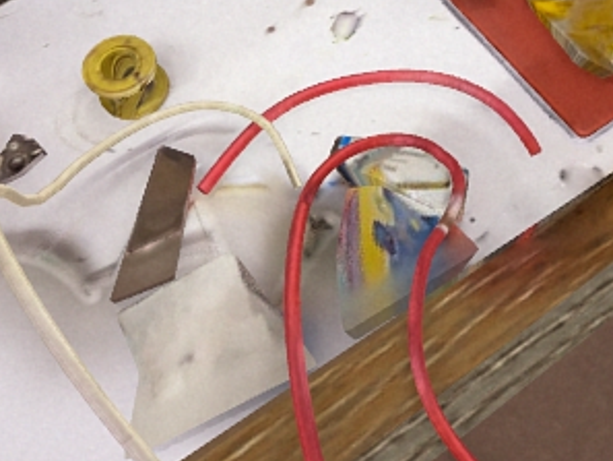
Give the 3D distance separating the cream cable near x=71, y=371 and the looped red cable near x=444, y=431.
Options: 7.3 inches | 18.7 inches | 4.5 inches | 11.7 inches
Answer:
4.5 inches
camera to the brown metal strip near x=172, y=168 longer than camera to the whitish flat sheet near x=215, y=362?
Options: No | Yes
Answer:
Yes
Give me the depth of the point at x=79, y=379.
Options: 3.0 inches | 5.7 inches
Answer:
5.7 inches
